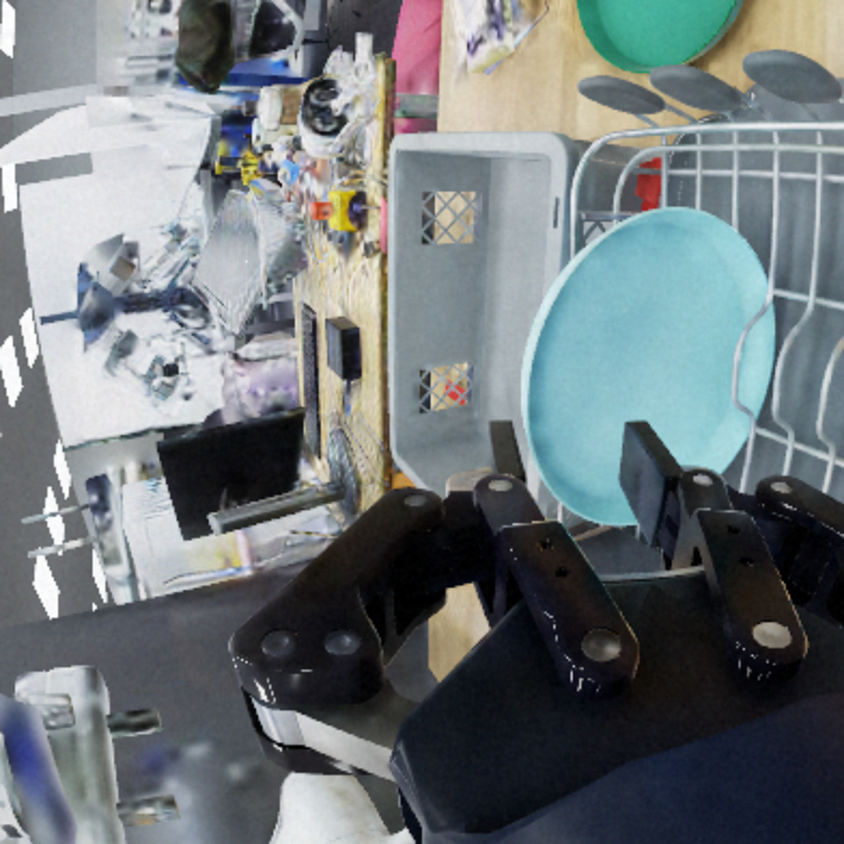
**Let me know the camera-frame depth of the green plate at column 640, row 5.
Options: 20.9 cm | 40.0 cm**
40.0 cm

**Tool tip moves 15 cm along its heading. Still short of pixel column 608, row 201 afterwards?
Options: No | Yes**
Yes

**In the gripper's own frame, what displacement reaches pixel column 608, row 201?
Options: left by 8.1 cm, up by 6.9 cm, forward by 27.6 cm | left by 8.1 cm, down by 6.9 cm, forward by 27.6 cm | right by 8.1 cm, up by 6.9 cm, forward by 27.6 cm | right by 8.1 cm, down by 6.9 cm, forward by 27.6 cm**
right by 8.1 cm, up by 6.9 cm, forward by 27.6 cm

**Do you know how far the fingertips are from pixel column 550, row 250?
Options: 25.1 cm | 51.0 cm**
25.1 cm

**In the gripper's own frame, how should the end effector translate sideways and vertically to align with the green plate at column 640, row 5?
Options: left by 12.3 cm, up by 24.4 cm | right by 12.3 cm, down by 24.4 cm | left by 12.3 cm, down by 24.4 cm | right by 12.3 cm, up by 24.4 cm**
right by 12.3 cm, up by 24.4 cm

